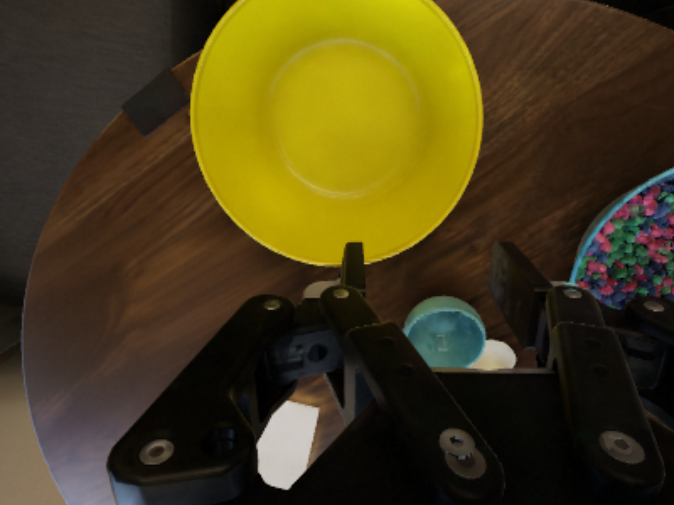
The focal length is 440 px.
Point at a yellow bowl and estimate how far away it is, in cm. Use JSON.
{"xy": [317, 148], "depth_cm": 32.6}
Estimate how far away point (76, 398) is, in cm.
42.8
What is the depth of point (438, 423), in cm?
7.1
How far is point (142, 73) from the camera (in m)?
0.998
